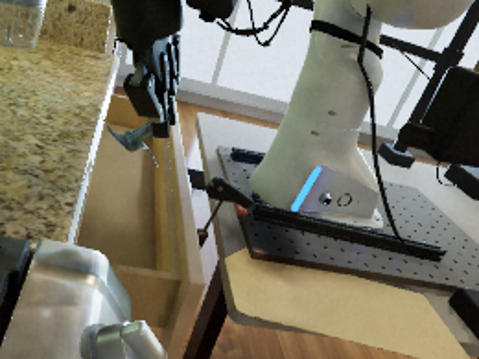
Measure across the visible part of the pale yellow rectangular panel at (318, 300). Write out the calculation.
True size: about 28.0 cm
Opposite edges: (228, 277), (451, 334)
Apparent size = sqrt((451 - 228)^2 + (334 - 277)^2) = 230 px
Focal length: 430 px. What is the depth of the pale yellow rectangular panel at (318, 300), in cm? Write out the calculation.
Distance = focal length * true size / apparent size = 430 * 28.0 / 230 = 52.3 cm
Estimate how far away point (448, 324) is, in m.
0.543
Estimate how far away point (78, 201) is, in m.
0.453
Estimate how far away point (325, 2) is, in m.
0.583
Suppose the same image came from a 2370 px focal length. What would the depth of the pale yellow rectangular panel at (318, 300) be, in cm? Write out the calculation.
Distance = focal length * true size / apparent size = 2370 * 28.0 / 230 = 288.5 cm
